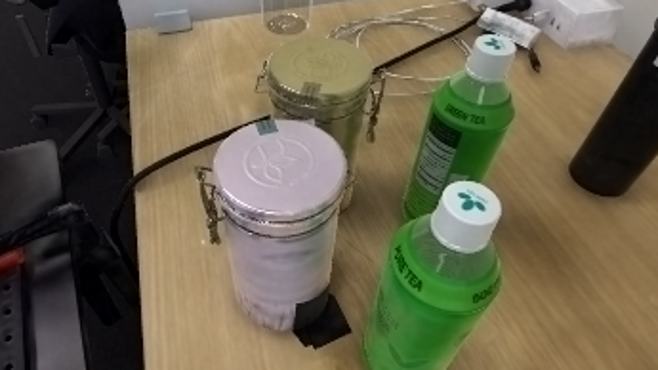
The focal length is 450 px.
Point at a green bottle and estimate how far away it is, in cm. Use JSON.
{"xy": [420, 334], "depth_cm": 28.1}
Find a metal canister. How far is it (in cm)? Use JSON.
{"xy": [311, 84], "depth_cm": 37.0}
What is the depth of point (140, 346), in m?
1.15
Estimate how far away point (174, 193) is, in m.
0.51
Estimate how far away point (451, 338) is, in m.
0.28
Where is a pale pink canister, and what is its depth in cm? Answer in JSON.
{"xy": [279, 285], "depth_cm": 34.2}
